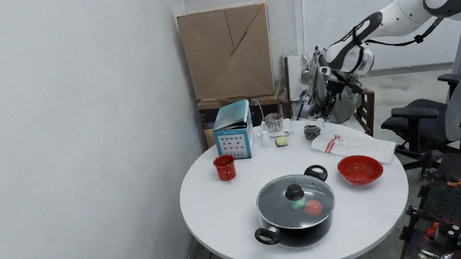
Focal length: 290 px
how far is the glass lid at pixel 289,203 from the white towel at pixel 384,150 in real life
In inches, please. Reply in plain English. The vector from the white towel at pixel 384,150 to the glass lid at pixel 289,203 has a length of 23.0 inches.
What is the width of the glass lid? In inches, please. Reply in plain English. The width across the glass lid works out to 9.7 inches.
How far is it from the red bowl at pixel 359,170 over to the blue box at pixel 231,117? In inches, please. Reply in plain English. As the crow flies, the red bowl at pixel 359,170 to the blue box at pixel 231,117 is 23.2 inches.
